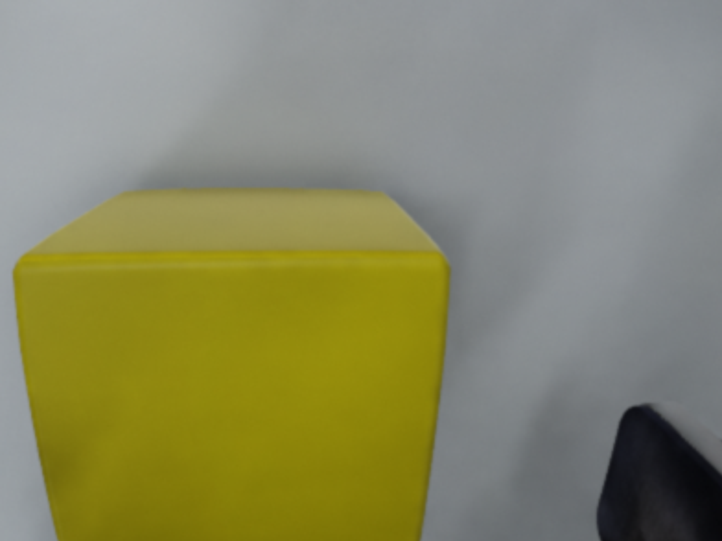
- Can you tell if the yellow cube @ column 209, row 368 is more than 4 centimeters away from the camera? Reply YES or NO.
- YES
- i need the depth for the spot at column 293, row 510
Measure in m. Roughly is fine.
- Around 0.07 meters
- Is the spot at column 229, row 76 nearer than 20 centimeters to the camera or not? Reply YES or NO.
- YES
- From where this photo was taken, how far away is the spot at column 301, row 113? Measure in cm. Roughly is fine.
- Around 11 centimeters
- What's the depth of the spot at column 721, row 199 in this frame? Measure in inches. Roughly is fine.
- Around 5 inches
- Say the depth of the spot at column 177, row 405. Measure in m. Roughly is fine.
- Around 0.07 meters
